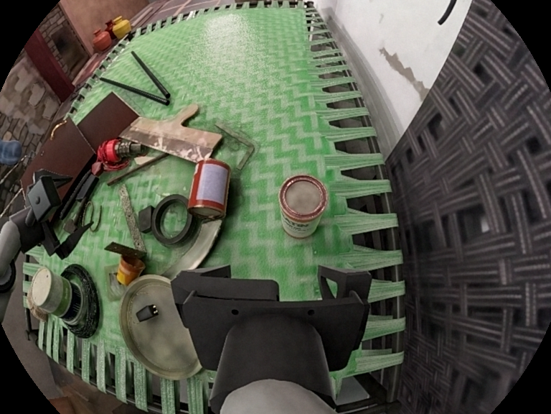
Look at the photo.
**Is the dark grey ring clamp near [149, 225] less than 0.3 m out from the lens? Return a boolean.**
False

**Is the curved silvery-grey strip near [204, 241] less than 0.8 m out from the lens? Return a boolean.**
True

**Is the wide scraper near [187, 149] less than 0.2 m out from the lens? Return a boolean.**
False

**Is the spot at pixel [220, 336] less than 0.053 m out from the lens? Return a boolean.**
False

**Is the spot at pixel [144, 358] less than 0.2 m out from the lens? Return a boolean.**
False

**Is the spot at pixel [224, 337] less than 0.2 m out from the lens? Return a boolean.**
True

